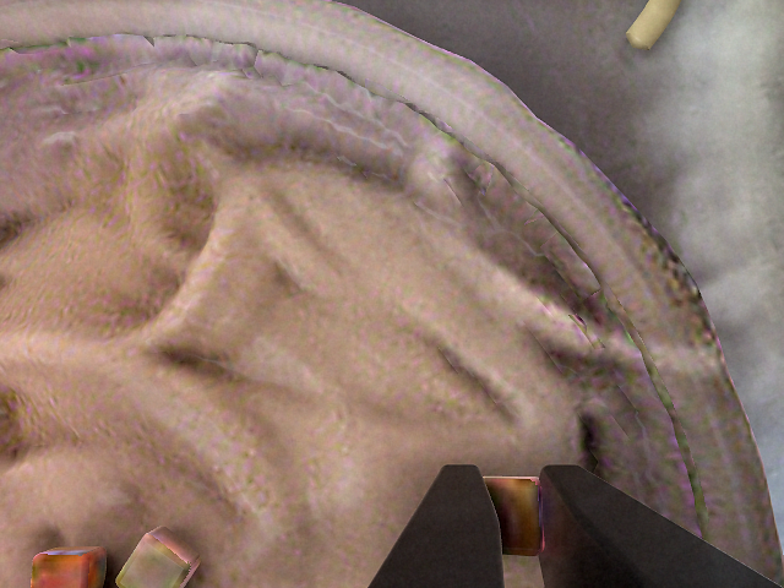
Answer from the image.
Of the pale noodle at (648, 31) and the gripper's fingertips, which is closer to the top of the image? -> The pale noodle at (648, 31).
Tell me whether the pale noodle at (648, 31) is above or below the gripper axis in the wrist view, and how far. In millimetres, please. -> 63 millimetres up.
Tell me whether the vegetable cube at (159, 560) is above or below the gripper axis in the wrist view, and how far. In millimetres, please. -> 13 millimetres down.
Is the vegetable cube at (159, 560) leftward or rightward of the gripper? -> Left.
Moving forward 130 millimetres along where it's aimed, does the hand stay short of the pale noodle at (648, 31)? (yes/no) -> No.
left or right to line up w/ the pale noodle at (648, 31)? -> Right.
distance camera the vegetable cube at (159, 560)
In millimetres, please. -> Approximately 85 millimetres.
